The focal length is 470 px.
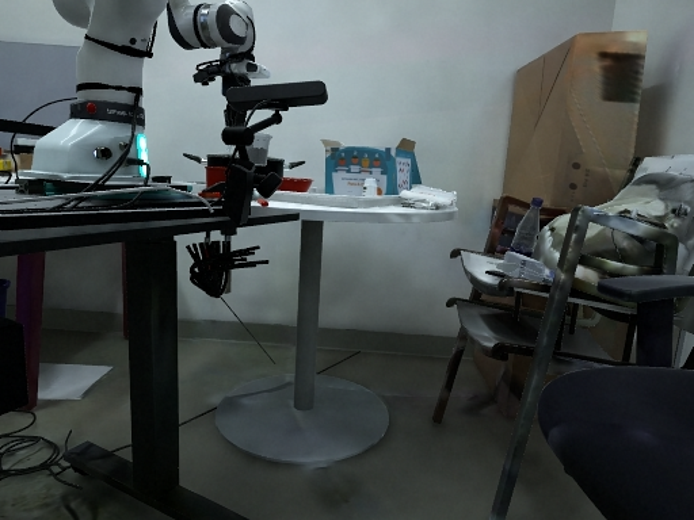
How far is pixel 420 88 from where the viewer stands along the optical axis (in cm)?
204.7

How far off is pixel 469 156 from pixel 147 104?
146.3cm

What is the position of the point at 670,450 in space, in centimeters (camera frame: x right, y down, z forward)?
(42.2, 24.9, 61.4)

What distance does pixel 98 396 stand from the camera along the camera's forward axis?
1.691 m

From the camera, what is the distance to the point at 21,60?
2024 millimetres

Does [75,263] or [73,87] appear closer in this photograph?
[73,87]

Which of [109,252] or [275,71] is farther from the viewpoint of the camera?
[109,252]

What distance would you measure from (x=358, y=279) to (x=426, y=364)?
499 millimetres

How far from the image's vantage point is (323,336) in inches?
89.20

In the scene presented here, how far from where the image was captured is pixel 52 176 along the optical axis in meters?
0.768

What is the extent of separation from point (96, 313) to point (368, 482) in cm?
166.2

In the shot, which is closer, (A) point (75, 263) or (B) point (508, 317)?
(B) point (508, 317)

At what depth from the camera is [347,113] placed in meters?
2.080

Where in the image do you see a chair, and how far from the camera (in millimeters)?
[532, 332], 1448 millimeters

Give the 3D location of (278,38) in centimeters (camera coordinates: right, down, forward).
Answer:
(-29.7, -96.0, 203.9)

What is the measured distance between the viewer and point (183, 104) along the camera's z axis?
6.918 ft

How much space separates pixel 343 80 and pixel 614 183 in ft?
3.799

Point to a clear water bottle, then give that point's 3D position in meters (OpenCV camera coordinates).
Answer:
[525, 234], at (0.501, -0.070, 1.322)

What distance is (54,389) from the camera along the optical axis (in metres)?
1.717

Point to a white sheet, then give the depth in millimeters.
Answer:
[57, 375], 1824 millimeters
